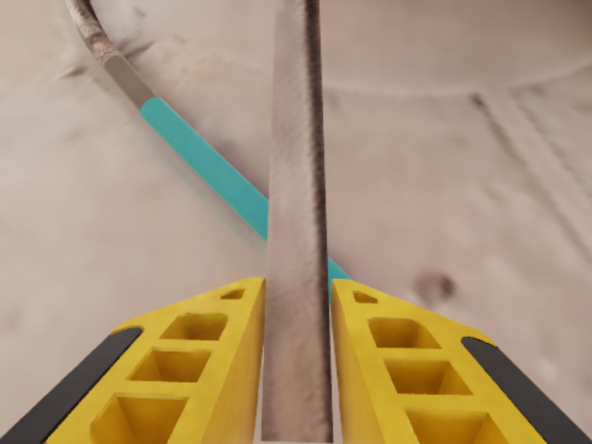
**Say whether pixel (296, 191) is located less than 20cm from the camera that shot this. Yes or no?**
Yes

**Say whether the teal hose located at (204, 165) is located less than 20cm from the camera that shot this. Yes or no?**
Yes

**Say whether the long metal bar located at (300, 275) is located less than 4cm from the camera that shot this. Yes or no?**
No

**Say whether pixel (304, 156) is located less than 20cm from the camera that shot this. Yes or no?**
Yes

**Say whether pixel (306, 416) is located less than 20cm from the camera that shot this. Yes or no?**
Yes

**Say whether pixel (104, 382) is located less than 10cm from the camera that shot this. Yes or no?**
Yes

